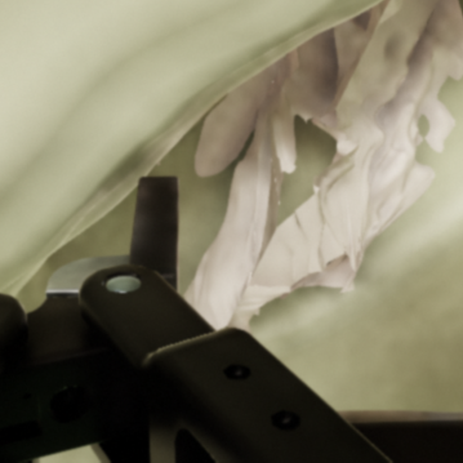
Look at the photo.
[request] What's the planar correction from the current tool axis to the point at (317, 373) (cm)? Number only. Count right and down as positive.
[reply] [1.1, 8.9]
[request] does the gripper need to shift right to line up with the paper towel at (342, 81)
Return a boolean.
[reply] True
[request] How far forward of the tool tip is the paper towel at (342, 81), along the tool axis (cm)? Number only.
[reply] 6.8
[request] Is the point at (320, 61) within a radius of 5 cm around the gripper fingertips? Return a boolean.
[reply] False
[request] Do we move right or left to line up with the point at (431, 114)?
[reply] right
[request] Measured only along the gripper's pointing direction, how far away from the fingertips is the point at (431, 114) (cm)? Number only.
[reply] 9.8
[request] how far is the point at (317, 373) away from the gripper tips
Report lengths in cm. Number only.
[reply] 11.3
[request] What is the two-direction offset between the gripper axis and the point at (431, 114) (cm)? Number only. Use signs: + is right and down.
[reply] [4.6, 1.7]
